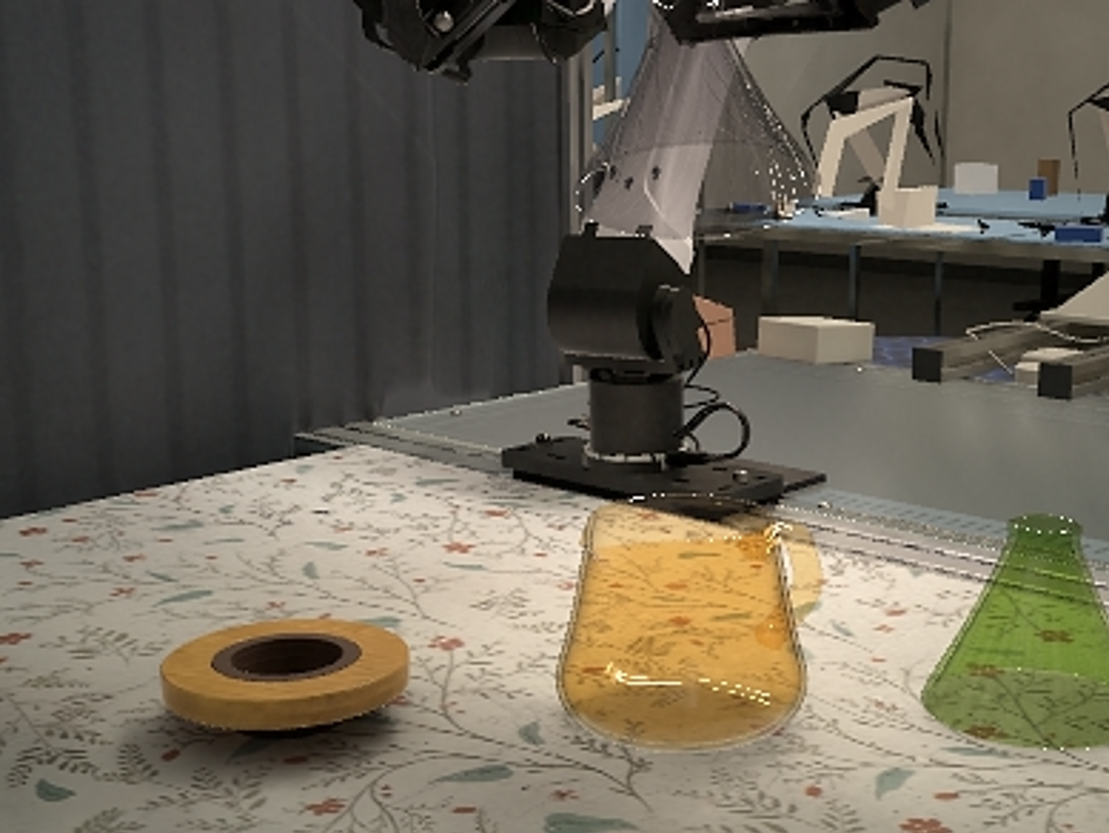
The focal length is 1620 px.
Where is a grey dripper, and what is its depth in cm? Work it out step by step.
Position in the image: (691, 115)
Edges: (620, 105), (820, 191)
Size in the image = √((820 − 620)² + (191 − 105)²) = 218 px
True size ≈ 9.4 cm
Distance from the camera = focal length × true size / size in the image = 1620 × 9.4 / 218 = 69.9 cm
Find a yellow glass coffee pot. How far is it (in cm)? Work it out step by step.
Position in the image: (679, 643)
Edges: (573, 607), (797, 640)
Size in the image = √((797 − 573)² + (640 − 607)²) = 226 px
True size ≈ 9.1 cm
Distance from the camera = focal length × true size / size in the image = 1620 × 9.1 / 226 = 65.2 cm
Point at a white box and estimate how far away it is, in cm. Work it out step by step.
Position in the image: (782, 332)
Edges: (758, 340), (871, 340)
Size in the image = 871 − 758 = 113 px
True size ≈ 11.0 cm
Distance from the camera = focal length × true size / size in the image = 1620 × 11.0 / 113 = 157.7 cm
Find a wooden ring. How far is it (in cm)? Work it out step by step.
Position in the image: (269, 660)
Edges: (159, 678), (409, 678)
Size in the image = 409 − 159 = 250 px
True size ≈ 9.8 cm
Distance from the camera = focal length × true size / size in the image = 1620 × 9.8 / 250 = 63.5 cm
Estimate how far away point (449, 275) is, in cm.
134.5
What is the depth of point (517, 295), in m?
1.410
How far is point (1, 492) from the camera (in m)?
1.077
